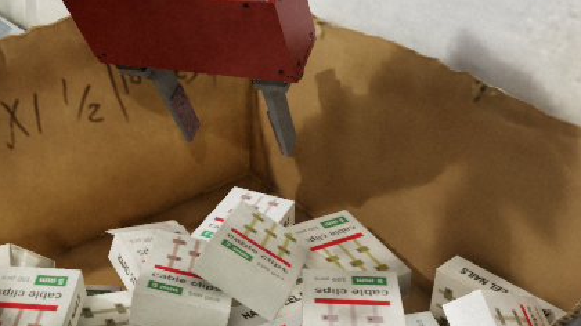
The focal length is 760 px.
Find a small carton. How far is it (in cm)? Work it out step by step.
Pixel: (180, 289)
Edge pixels: (139, 275), (232, 297)
Span in pixels = sqrt((232 - 139)**2 + (297 - 275)**2) = 96 px
Real span ~ 6.2 cm
Distance from the camera = focal length * real span / span in pixels = 760 * 6.2 / 96 = 49.1 cm
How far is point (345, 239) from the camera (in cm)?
60.1
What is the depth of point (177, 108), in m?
0.62
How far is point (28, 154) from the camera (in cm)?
63.0
